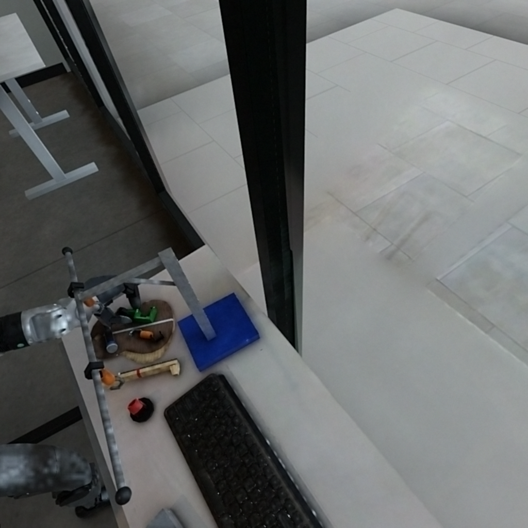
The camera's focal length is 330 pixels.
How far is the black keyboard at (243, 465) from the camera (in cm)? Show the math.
Real size ≈ 13.5 cm
Endpoints: (201, 493), (272, 447)
Size in the image = √((272 − 201)² + (493 − 447)²) = 85 px
Depth = focal length × real size ÷ size in the image = 330 × 13.5 ÷ 85 = 52.4 cm
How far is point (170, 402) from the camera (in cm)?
64.4
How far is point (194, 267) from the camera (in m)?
0.839
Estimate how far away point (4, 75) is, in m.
1.773
